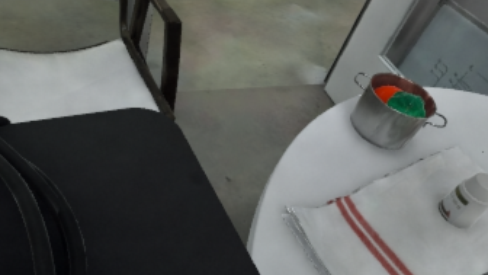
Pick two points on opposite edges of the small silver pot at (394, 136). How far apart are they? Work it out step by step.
True span: about 11.0 cm
Edges: (398, 75), (398, 149)
Apparent span = 149 - 75 = 74 px
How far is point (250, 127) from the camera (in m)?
1.62
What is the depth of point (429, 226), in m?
0.49
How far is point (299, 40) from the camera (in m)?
2.21
